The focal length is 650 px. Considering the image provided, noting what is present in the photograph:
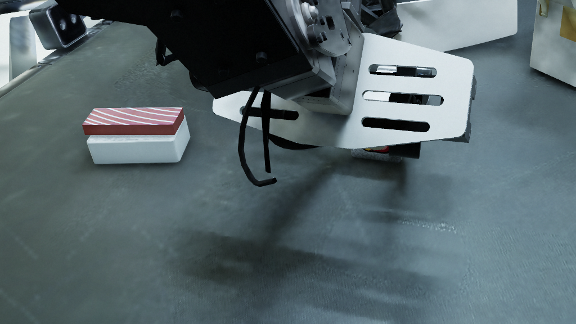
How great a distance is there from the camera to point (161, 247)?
0.428 m

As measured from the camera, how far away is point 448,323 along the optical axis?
350 millimetres

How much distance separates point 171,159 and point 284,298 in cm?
17.1

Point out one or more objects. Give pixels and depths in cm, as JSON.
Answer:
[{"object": "white block", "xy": [152, 144], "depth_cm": 49.5}]

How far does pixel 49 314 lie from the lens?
1.283 feet

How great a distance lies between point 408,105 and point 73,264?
23.8 centimetres

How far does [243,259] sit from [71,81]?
33.0 centimetres

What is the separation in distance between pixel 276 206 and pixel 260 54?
21.8 cm

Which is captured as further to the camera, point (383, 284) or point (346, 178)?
point (346, 178)

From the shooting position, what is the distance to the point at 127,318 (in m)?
0.381

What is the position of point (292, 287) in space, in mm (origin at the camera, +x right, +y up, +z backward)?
(2, -74, -385)

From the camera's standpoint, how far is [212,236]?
16.93 inches

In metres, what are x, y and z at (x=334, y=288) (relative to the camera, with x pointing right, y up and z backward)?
(0.027, -0.074, -0.380)

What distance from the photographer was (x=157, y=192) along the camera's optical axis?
0.477m

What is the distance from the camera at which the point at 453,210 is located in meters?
0.423

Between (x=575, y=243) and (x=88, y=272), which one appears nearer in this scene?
(x=575, y=243)

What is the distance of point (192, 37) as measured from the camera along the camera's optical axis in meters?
0.235

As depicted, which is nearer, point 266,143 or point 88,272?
point 266,143
